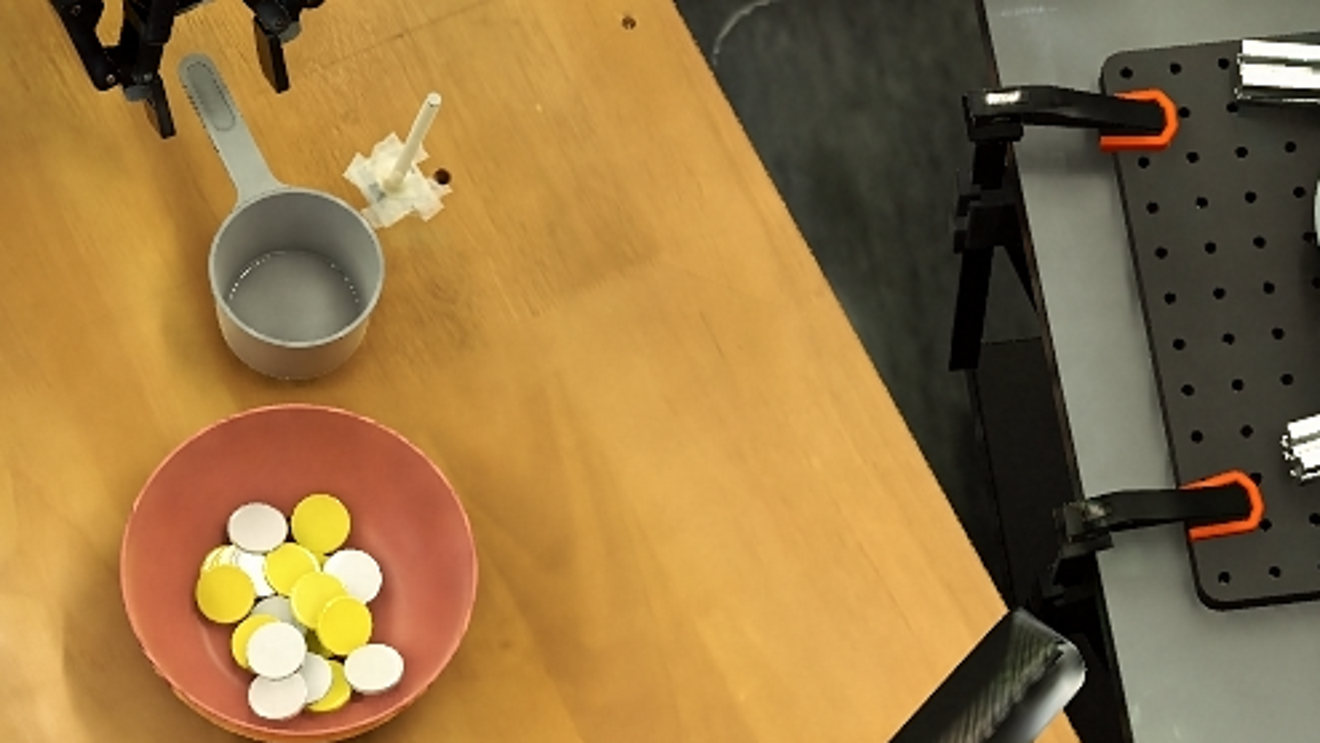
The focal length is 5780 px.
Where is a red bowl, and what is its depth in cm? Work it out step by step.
Location: (265, 453)
Edges: (176, 449), (421, 694)
Size in the image = sqrt((421 - 176)^2 + (694 - 449)^2) = 346 px
Real size: about 16.7 cm
Distance = focal length * real size / size in the image = 5780 * 16.7 / 346 = 279.0 cm
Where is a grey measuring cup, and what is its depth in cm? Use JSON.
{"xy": [332, 268], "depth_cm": 288.5}
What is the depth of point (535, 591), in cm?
283.4
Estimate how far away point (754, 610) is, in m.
2.841
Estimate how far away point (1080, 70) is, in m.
2.965
